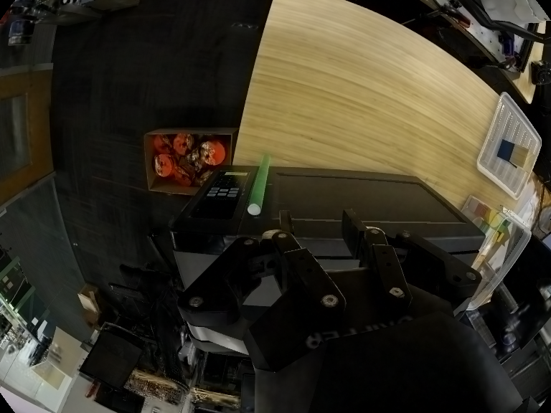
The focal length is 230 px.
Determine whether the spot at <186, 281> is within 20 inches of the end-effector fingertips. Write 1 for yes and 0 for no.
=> 1
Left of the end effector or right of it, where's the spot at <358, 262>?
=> right
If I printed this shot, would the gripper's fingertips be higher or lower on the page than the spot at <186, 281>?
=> higher
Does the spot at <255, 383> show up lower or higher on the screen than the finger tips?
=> lower
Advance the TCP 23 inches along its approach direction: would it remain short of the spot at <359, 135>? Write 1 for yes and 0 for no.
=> 0
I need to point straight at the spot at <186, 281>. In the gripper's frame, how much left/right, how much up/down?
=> 5.7 inches left, 4.6 inches down
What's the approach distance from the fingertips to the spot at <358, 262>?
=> 2.0 inches
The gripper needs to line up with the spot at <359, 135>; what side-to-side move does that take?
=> 5.5 inches right
